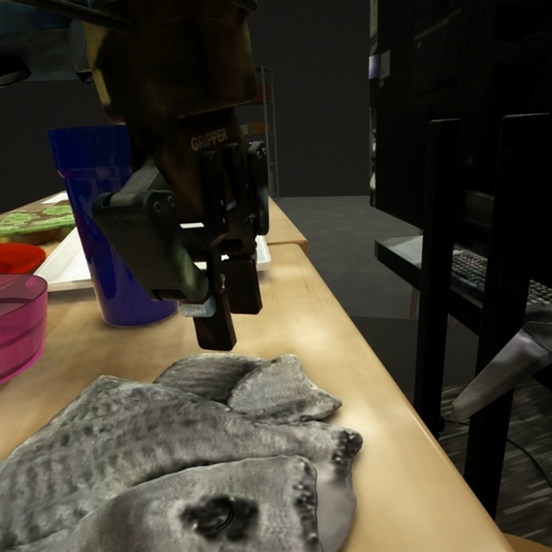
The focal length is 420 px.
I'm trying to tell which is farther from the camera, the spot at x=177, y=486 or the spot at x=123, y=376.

The spot at x=123, y=376 lies farther out.

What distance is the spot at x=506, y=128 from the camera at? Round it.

Somewhere near 72cm.

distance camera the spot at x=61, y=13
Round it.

It's about 14cm away.

